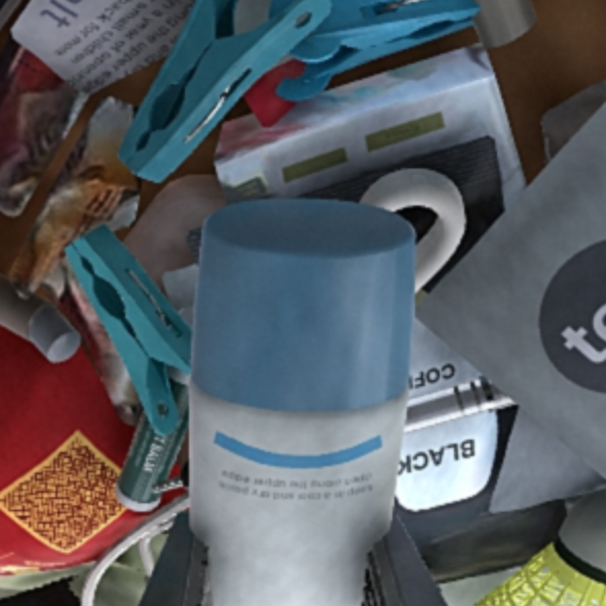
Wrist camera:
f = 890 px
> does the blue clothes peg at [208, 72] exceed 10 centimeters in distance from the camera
yes
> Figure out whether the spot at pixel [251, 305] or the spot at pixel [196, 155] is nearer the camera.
the spot at pixel [251, 305]
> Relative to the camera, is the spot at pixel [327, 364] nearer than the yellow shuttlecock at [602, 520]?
yes
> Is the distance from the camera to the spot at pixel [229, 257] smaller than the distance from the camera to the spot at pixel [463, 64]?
yes
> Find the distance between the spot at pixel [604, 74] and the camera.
roughly 25.5 centimeters
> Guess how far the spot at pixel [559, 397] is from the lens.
roughly 22.9 centimeters
